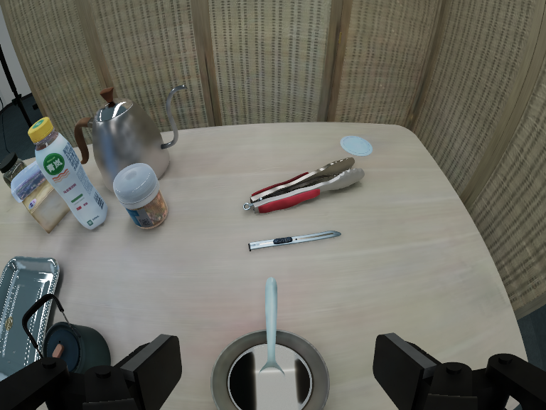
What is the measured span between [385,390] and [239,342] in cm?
19.3

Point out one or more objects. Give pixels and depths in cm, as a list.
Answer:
- dark teapot [92, 351]: 21.5 cm
- silver gooseneck kettle [137, 132]: 38.2 cm
- pale blue disc [356, 146]: 52.9 cm
- white bottle [75, 185]: 30.9 cm

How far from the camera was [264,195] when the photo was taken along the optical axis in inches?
16.14

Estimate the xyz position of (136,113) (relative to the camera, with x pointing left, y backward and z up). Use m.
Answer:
(0.241, -0.379, 0.161)

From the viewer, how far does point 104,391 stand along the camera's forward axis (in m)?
0.041

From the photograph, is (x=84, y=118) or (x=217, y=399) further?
(x=84, y=118)

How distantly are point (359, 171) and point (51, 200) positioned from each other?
1.936ft

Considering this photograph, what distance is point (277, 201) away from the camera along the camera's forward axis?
1.323ft

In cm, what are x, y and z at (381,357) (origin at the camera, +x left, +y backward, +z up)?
(-4.5, -8.4, -6.3)

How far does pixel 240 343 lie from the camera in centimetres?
23.8

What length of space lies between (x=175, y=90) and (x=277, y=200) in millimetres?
248

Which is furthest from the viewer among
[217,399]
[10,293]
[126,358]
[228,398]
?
[10,293]

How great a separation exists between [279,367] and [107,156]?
419 millimetres

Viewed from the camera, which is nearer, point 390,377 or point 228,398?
point 390,377

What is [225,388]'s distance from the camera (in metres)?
0.220

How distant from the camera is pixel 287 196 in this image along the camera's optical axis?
40.7 centimetres

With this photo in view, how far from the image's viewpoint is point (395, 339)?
0.081 m

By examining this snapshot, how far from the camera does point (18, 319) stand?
0.242 meters
